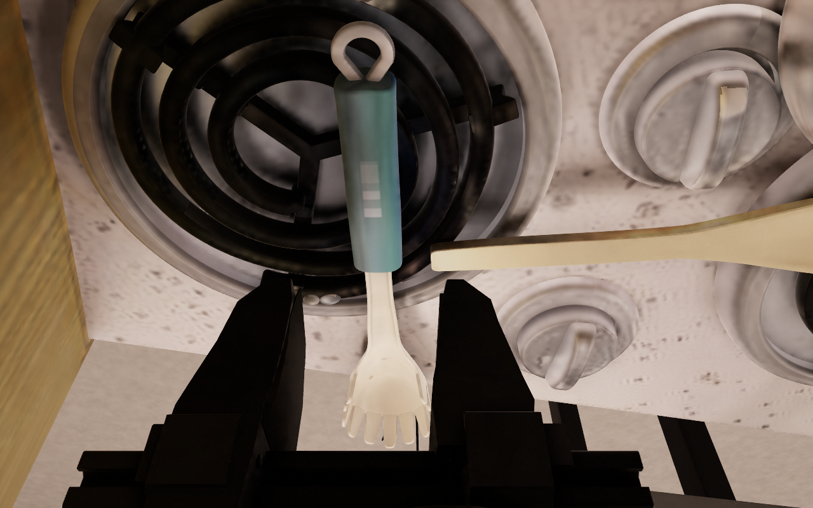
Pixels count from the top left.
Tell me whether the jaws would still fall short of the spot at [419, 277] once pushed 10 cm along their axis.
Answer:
No
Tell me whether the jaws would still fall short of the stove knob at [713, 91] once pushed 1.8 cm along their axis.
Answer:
Yes
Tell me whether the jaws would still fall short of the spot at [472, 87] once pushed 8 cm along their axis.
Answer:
No
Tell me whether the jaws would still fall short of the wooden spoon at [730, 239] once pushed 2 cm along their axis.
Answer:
Yes
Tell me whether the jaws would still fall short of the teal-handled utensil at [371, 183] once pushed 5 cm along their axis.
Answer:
No
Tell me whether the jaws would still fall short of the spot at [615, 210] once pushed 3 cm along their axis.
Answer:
Yes
